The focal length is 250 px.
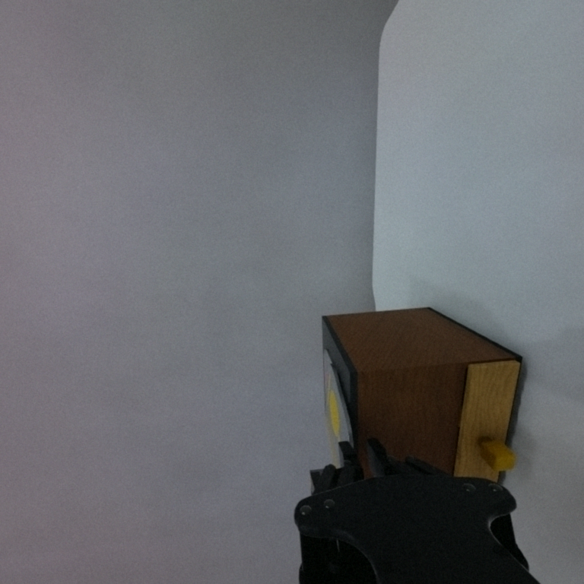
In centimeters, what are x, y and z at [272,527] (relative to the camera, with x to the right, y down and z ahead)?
(-5.3, 64.3, 68.4)

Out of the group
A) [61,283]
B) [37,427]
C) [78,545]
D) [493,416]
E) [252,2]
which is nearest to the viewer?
[493,416]

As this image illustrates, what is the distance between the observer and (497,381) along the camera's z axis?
0.616ft

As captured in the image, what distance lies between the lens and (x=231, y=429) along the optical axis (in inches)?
22.84

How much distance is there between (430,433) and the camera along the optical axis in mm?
203

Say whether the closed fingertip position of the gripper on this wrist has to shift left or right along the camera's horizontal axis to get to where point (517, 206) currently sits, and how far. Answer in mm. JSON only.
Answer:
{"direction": "right", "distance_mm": 124}

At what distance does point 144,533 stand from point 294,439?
49.0 cm

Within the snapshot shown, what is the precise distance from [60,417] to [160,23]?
0.754 metres

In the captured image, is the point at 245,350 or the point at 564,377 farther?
the point at 245,350

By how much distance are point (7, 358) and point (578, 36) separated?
85.5 centimetres

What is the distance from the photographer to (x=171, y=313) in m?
0.491

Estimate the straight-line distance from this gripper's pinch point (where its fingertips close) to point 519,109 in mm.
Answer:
268

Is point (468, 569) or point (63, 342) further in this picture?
point (63, 342)

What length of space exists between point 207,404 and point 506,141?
625mm

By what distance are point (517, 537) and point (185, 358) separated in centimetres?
51.9

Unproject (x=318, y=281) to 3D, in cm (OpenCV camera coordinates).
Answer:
(5.1, -2.0, 49.1)

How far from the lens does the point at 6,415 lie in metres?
0.533

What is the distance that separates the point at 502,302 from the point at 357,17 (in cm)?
45.9

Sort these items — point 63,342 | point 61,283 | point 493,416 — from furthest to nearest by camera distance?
point 63,342
point 61,283
point 493,416

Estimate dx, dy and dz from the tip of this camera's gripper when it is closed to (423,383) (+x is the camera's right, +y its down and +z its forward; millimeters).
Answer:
(55, -39, 21)

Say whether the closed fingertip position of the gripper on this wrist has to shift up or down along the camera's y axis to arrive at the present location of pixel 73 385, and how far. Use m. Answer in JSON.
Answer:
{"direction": "down", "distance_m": 0.088}

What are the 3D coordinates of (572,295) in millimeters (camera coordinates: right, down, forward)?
(175, 2, 156)

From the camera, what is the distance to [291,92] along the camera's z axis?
0.398 metres

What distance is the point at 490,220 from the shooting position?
21.1 cm

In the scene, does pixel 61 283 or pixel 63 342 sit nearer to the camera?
pixel 61 283

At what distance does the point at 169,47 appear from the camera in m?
0.372

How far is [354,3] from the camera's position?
0.371 meters
